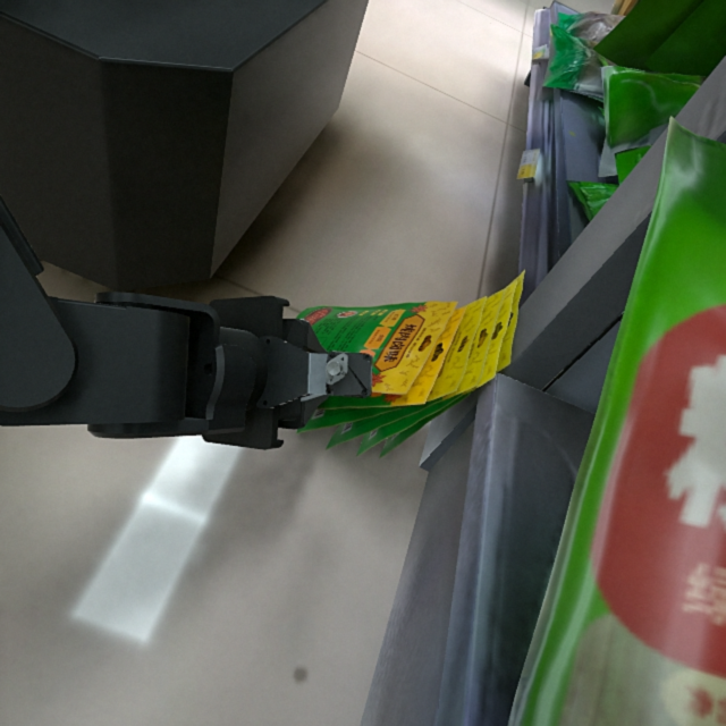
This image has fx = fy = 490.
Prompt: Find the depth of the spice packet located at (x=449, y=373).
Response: approximately 39.4 centimeters

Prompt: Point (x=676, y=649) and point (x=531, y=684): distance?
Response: approximately 4.5 centimeters

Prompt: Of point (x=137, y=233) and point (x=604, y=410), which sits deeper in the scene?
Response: point (x=137, y=233)

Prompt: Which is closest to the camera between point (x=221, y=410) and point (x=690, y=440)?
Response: point (x=690, y=440)

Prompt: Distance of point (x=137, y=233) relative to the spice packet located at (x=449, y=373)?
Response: approximately 28.9 centimeters

